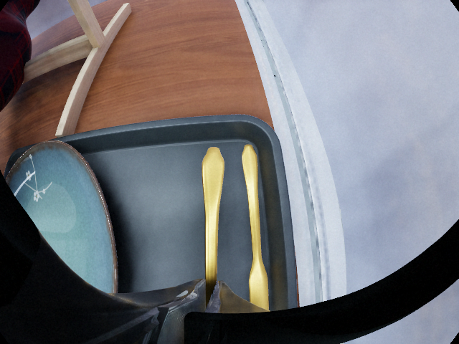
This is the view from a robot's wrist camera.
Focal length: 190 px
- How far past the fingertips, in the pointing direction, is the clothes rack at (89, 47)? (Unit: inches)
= 6.1
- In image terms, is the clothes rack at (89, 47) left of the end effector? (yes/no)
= yes
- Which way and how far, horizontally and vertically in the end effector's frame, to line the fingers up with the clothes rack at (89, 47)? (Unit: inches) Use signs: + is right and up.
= [-7.5, 7.6]
